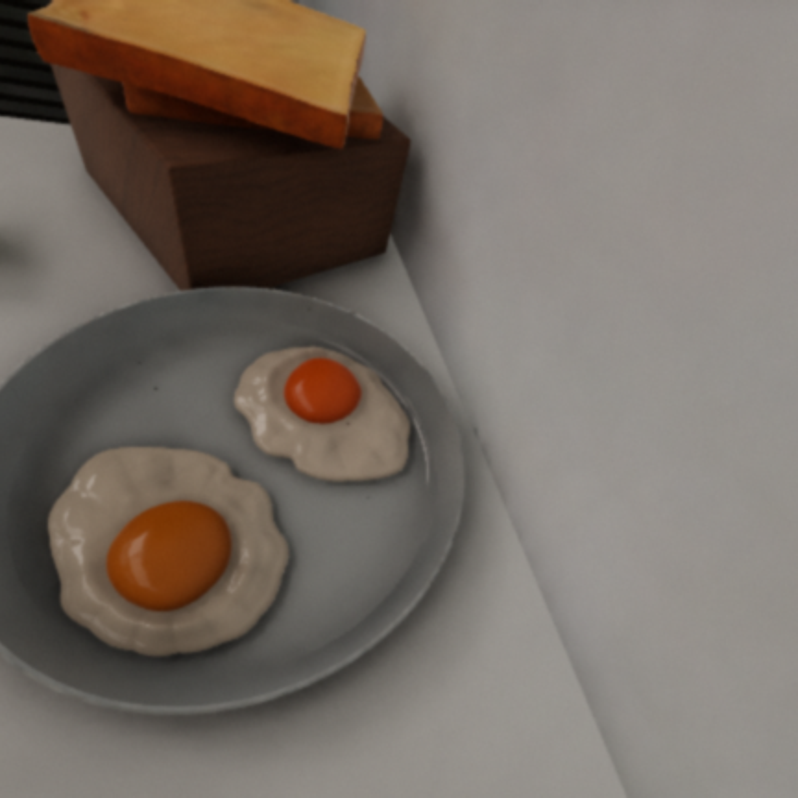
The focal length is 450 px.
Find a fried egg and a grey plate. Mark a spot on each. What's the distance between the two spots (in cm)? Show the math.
Fried egg: pixel (145, 549), depth ~ 15.1 cm
Grey plate: pixel (337, 531), depth ~ 19.1 cm
Difference across the image ~ 5.5 cm
Depth difference = 19.1 - 15.1 = 4.0 cm
Distance = sqrt(difference across the image**2 + depth difference**2) = sqrt(5.5**2 + 4.0**2) = 6.8 cm
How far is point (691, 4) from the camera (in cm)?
11.7
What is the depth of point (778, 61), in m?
0.101
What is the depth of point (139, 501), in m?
0.168
